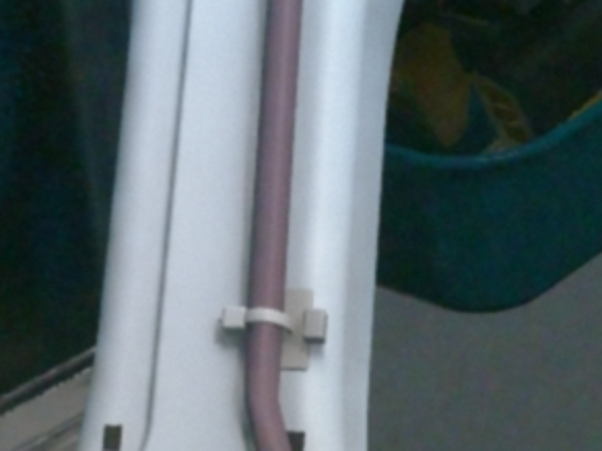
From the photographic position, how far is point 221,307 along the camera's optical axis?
413mm

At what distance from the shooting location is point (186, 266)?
0.417 m

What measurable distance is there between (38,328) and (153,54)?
34.1 centimetres

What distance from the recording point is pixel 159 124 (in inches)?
16.96

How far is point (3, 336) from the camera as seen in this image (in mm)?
755

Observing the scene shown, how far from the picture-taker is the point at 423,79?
849 millimetres

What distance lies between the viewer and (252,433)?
0.399m

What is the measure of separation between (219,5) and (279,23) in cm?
1.7

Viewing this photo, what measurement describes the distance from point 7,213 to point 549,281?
0.617 ft

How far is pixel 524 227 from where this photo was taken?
29.83 inches

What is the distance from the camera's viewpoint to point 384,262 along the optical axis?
786 mm

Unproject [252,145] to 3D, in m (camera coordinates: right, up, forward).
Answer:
(-0.009, 0.015, 0.424)

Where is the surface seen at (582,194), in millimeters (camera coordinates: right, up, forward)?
(96, 11, 776)

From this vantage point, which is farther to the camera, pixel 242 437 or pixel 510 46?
pixel 510 46

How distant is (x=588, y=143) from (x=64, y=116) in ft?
0.582

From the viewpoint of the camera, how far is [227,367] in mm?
408

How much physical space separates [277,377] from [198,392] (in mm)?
15

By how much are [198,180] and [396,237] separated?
0.355 metres

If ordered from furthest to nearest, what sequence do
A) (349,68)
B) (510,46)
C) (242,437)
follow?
(510,46) → (349,68) → (242,437)

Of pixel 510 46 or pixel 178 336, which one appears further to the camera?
pixel 510 46

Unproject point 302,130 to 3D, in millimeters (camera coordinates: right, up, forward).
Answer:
(0, 18, 426)

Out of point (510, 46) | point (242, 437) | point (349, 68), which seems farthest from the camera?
point (510, 46)
